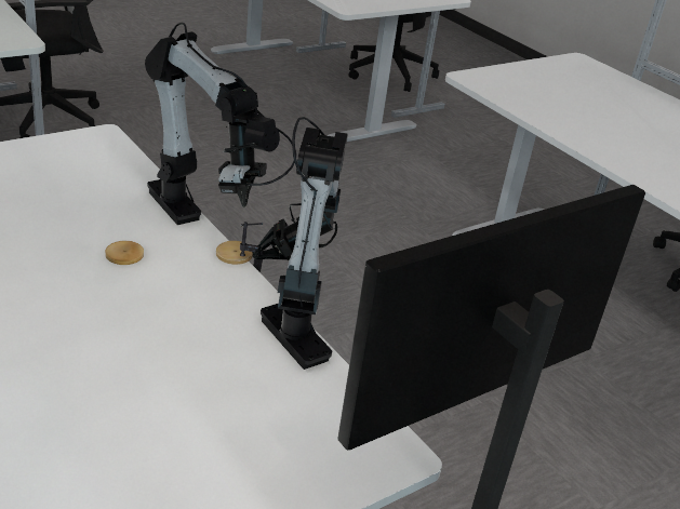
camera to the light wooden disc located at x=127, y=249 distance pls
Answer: Looks like 2.08 m.
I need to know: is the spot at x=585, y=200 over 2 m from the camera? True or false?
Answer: false
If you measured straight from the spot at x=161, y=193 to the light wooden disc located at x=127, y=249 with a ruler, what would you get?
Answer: ~0.24 m
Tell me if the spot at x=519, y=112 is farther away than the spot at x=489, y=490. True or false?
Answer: true
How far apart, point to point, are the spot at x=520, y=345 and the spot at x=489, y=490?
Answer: Best guess: 0.30 m.
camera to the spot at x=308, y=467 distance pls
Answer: It's roughly 1.58 m from the lens.
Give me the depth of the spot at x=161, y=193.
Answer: Its depth is about 2.26 m.
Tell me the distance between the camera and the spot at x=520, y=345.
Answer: It's roughly 1.29 m from the lens.
